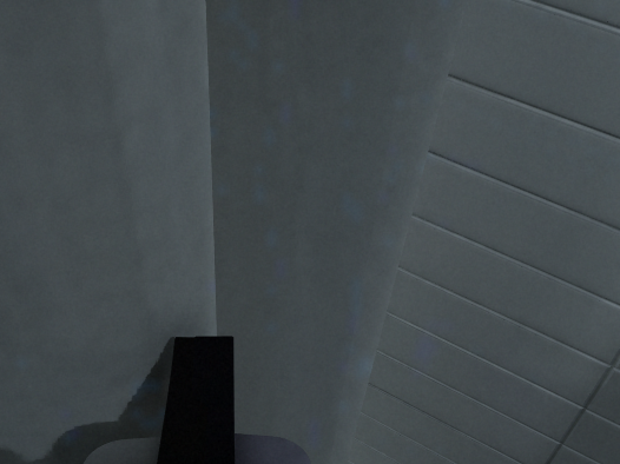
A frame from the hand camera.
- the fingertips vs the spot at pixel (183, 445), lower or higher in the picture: Higher
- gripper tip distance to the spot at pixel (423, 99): 14 cm
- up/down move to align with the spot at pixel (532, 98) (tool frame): Down 7 cm
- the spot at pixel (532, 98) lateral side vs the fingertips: Right
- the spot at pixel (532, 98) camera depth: 53 cm
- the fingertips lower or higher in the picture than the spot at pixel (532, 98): Lower
